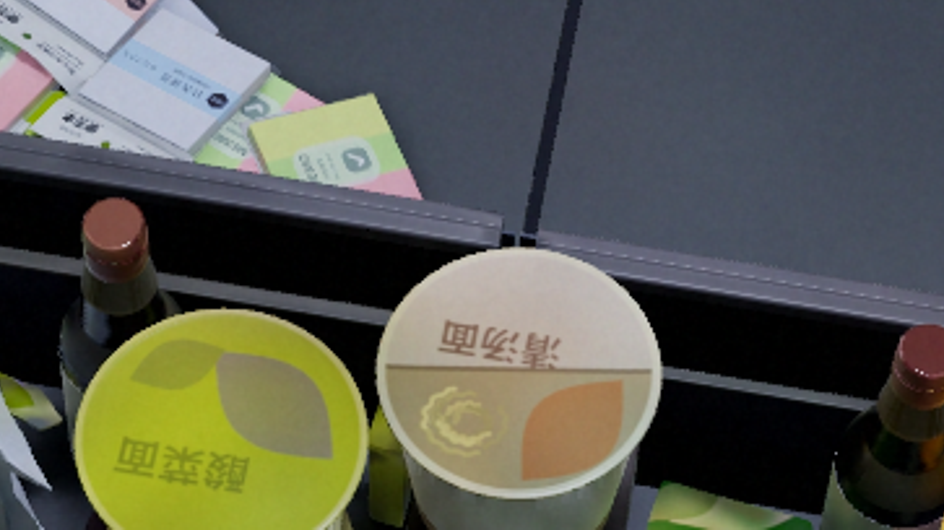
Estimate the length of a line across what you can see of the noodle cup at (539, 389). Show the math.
Physical span ≈ 13.9 cm
Opposite edges: (377, 389), (660, 389)
Span in pixels = 660 - 377 = 283 px
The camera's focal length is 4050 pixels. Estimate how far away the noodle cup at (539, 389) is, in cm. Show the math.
Distance = focal length × physical span / span in pixels = 4050 × 13.9 / 283 = 198.9 cm
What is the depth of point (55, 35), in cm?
228.4
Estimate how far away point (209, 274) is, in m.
2.225
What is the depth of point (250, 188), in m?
2.148
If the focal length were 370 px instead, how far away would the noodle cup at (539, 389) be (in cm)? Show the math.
Distance = focal length × physical span / span in pixels = 370 × 13.9 / 283 = 18.2 cm
